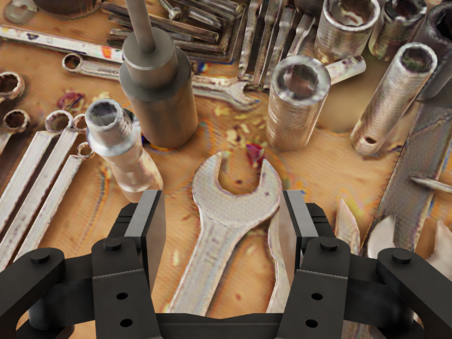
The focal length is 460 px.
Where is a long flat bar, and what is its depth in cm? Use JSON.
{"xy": [97, 50], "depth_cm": 30.8}
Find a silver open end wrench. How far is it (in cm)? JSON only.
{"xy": [212, 255], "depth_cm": 25.8}
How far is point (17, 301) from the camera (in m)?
0.11
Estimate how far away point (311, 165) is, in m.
0.28
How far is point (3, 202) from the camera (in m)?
0.27
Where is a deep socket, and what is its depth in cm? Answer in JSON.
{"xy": [289, 96], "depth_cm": 23.1}
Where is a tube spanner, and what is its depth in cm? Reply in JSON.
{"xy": [381, 105], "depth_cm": 23.6}
